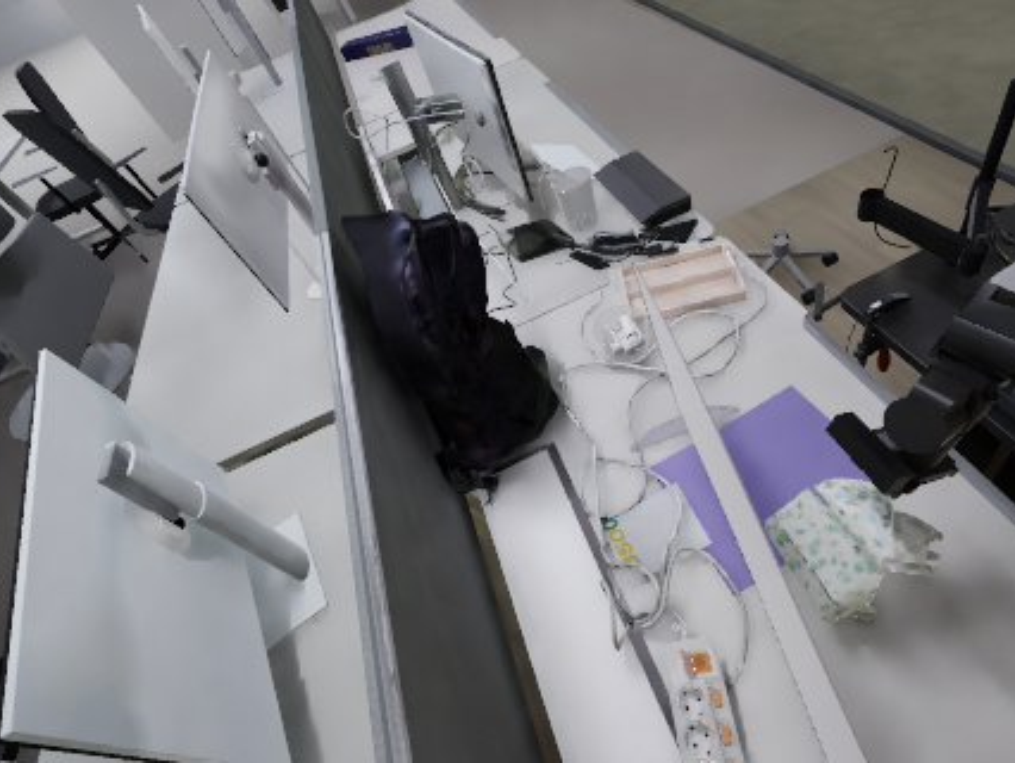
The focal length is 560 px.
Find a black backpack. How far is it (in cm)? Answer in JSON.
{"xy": [446, 339], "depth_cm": 86.1}
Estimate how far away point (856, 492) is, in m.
0.712
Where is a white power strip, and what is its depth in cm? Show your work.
Location: (682, 671)
Opposite edges: (669, 702), (726, 688)
Apparent size = √((726 - 669)² + (702 - 688)²) = 59 px
True size ≈ 7.7 cm
Depth = focal length × true size / apparent size = 560 × 7.7 / 59 = 73.1 cm
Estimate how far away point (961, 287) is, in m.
1.078
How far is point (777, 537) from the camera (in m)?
0.783
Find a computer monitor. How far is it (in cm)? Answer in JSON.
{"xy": [439, 56], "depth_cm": 149.7}
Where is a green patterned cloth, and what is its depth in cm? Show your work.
Location: (847, 559)
Opposite edges: (798, 581), (898, 511)
Apparent size = √((898 - 798)² + (581 - 511)²) = 122 px
True size ≈ 15.7 cm
Depth = focal length × true size / apparent size = 560 × 15.7 / 122 = 72.1 cm
